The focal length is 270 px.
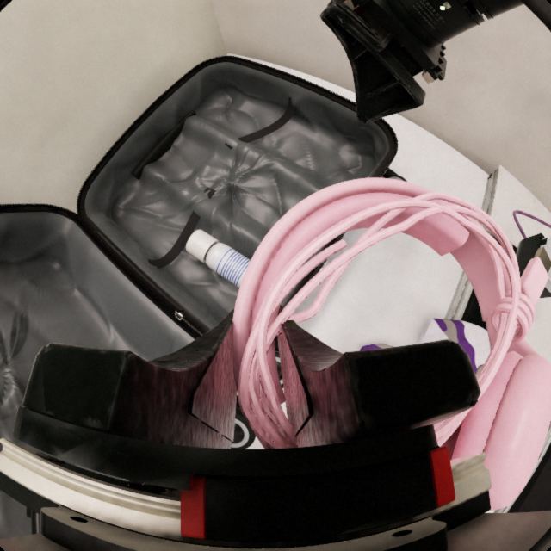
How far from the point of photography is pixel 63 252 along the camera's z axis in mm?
342

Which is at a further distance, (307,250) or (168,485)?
(307,250)

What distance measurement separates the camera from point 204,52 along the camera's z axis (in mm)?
493

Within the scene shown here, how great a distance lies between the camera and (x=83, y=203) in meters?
0.354

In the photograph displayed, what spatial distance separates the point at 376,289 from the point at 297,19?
0.570 metres

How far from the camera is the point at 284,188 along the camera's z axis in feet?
1.364

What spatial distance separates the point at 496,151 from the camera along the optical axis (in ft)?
1.292

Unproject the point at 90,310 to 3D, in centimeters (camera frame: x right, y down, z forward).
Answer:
(-27.7, 5.2, 33.1)

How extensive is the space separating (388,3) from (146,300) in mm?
389

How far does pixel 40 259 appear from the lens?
1.073 feet

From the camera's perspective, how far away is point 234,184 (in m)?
0.420

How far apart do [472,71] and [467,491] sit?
567 mm

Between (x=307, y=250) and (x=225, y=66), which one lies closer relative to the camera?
(x=307, y=250)

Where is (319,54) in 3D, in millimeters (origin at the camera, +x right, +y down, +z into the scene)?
(99, -494, 446)

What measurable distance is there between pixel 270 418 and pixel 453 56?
56.9 centimetres

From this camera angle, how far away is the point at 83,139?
1.246 feet

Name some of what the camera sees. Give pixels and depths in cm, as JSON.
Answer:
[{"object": "pink headphones", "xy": [521, 415], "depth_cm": 6.6}]

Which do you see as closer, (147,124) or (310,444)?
(310,444)
